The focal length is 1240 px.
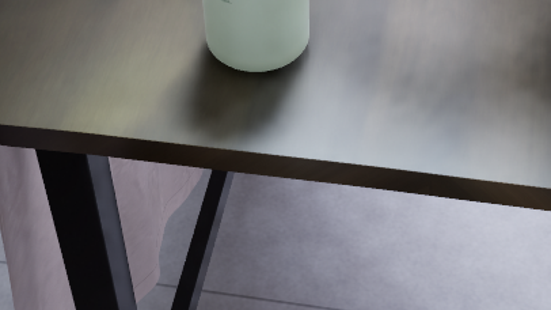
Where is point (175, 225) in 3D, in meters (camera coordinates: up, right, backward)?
(-0.095, -0.136, -1.695)

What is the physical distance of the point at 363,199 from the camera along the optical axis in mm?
1717

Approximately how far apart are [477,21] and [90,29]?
26.8cm

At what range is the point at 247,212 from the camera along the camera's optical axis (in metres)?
1.706

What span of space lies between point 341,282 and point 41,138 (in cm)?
86.7

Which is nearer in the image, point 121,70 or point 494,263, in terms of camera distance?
point 121,70

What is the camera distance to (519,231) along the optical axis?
1672mm

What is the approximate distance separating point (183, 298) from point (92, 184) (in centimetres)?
49.0

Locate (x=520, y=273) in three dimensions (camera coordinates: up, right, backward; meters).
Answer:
(-0.155, 0.320, -1.625)

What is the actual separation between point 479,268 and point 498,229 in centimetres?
7.3

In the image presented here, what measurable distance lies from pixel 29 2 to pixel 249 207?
858mm

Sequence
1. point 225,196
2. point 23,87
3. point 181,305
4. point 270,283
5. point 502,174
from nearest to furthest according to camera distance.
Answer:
point 502,174 → point 23,87 → point 181,305 → point 225,196 → point 270,283

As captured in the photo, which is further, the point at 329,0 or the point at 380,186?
the point at 329,0

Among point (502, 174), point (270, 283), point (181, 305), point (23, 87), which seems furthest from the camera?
point (270, 283)

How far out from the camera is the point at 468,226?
1680 millimetres

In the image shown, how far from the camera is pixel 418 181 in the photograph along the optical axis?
775 mm

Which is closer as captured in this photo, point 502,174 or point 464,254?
point 502,174

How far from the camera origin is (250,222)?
66.74 inches

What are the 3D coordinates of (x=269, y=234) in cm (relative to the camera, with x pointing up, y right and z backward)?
(-10.7, -0.8, -168.0)

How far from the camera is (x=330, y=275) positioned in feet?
5.354

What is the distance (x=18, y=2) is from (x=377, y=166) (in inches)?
11.67

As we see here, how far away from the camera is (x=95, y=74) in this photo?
83.5cm

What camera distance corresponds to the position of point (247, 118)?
31.62 inches
